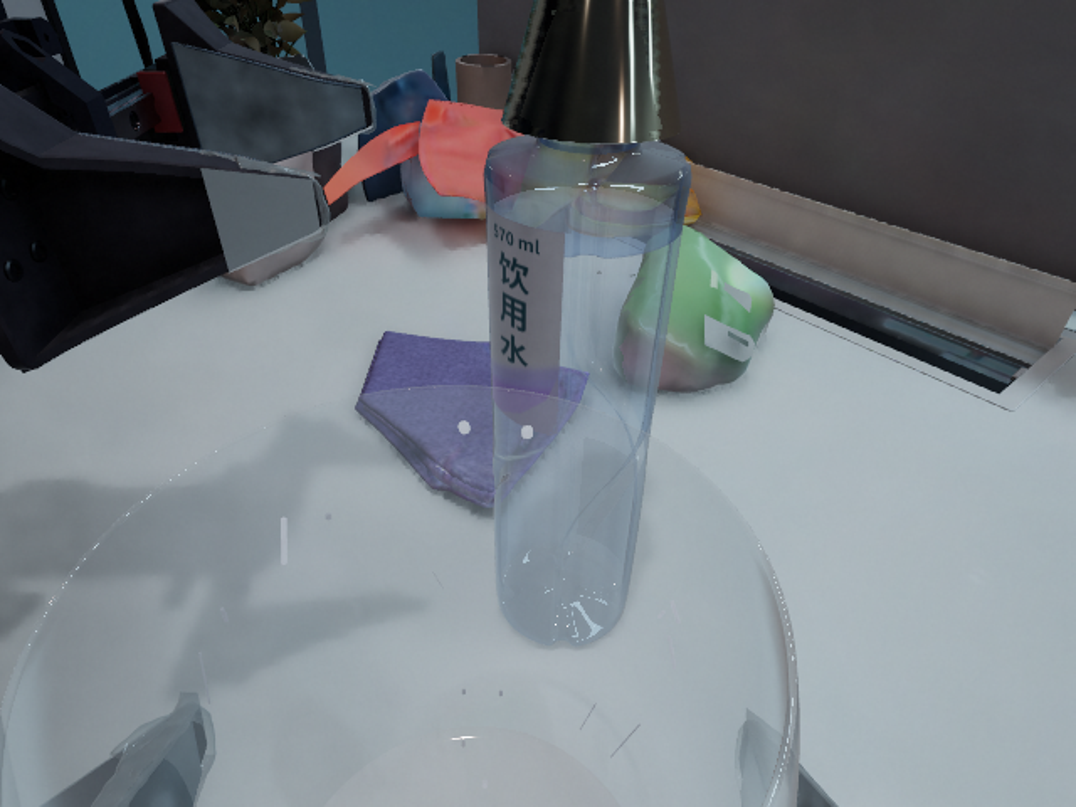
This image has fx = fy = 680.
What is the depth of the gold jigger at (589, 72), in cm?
18.2
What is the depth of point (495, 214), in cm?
19.8
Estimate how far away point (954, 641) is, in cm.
30.8
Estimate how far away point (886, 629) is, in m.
0.312
